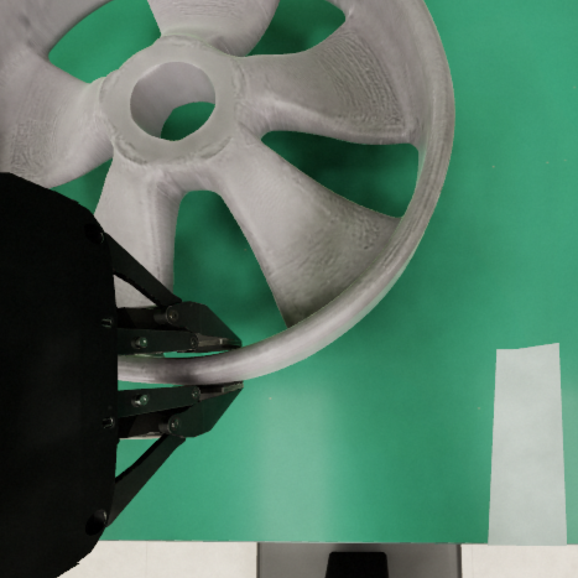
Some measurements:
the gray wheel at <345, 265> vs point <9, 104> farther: point <9, 104>
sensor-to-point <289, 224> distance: 17.7 cm
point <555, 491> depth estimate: 13.4 cm
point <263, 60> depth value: 18.7 cm
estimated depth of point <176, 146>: 17.7 cm
